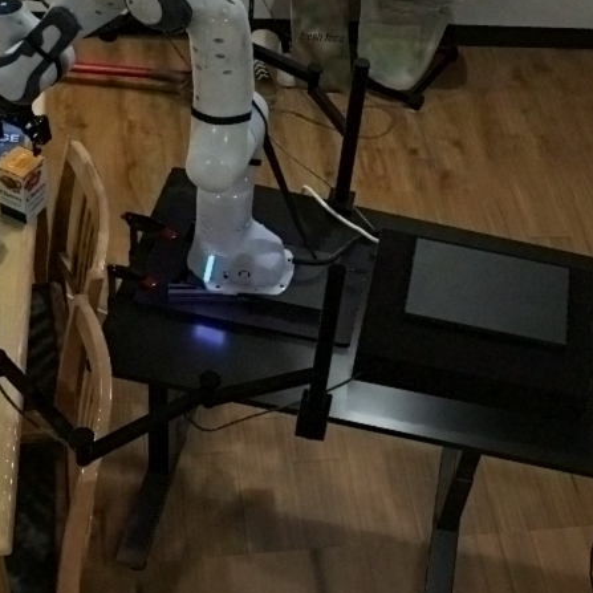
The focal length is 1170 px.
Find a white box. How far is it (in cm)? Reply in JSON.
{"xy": [16, 210], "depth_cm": 255.9}
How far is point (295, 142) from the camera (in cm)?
407.6
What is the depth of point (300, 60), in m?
4.181
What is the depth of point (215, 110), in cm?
211.8
